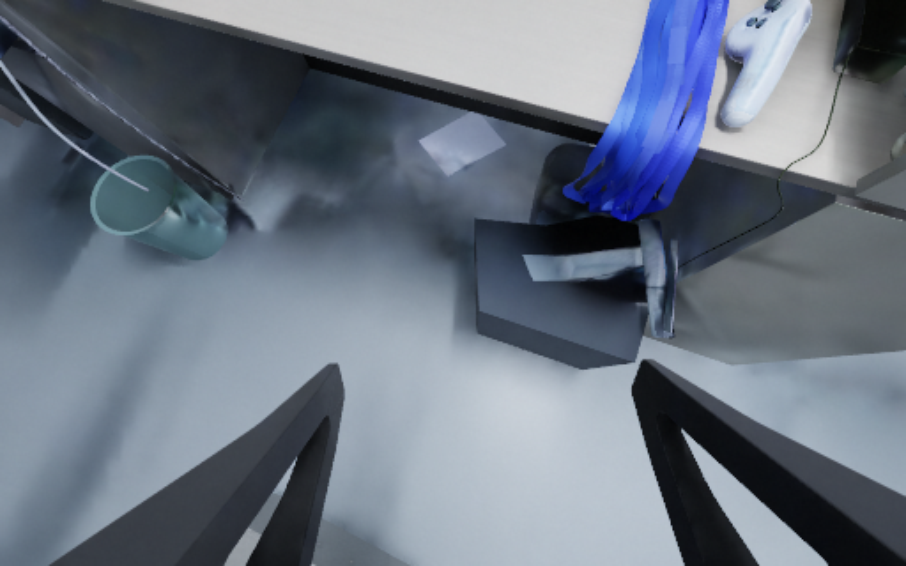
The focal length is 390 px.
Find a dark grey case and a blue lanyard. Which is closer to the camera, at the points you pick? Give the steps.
Dark grey case: pixel (558, 290), depth ≈ 75.3 cm
Blue lanyard: pixel (699, 59), depth ≈ 39.8 cm
Comparison: 39.8 < 75.3
Closer to the camera: blue lanyard
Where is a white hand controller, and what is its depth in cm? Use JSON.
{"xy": [767, 38], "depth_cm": 36.0}
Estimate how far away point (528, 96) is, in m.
0.409
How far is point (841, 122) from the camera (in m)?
0.382
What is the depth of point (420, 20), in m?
0.443
